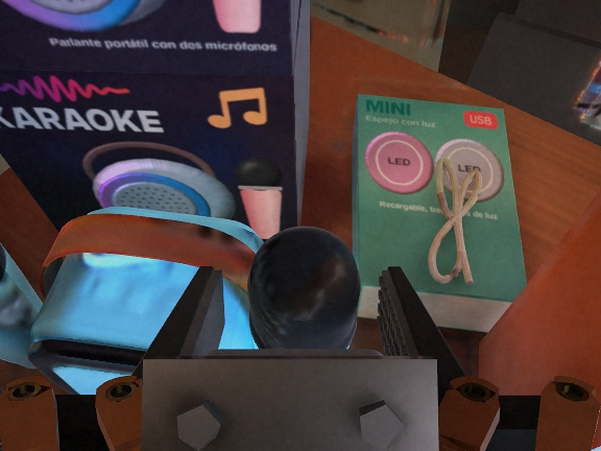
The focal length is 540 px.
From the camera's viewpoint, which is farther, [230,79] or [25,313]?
[25,313]

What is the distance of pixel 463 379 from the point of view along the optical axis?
0.110 metres

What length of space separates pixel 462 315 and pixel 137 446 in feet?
0.698

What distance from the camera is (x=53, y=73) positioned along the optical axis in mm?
207

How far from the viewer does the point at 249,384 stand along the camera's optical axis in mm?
50

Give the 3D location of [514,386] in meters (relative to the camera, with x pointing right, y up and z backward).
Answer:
(0.087, -0.065, -0.219)

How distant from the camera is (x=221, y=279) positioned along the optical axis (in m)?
0.174

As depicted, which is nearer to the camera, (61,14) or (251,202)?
(61,14)

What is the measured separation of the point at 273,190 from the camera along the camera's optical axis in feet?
0.870

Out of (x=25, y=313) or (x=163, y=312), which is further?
(x=25, y=313)

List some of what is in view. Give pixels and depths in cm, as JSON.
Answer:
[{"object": "light blue microphone", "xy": [296, 284], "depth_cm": 16.0}, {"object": "beige cord", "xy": [458, 210], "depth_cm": 27.4}]

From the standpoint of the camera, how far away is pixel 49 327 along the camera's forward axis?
20.6 cm

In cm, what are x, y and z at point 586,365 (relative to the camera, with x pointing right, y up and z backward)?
(8.4, -4.1, -15.8)

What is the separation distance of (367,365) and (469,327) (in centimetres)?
25.3

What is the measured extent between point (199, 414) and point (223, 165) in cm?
20.9

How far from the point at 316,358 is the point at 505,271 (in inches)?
9.10

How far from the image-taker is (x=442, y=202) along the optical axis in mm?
276

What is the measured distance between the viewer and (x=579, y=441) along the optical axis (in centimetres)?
9.4
